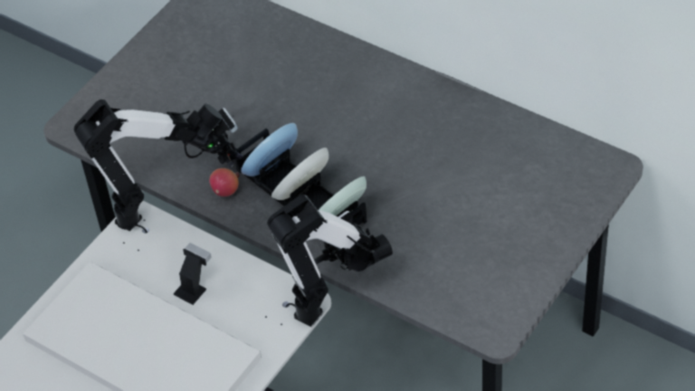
Estimate how far from the lens the white plate at (x=304, y=167) is. Measure in meters. Return JSON.
Answer:
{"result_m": 4.33}
Estimate how far from the lens the green plate at (x=340, y=200) is. Measure in meters. Return JSON.
Answer:
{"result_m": 4.25}
Estimate how far from the lens the surface at (x=343, y=363) is. Measure in meters. Return JSON.
Answer:
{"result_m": 5.04}
Estimate how far from the lens the surface at (x=233, y=360) is. Measure in meters. Return JSON.
Answer:
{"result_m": 4.12}
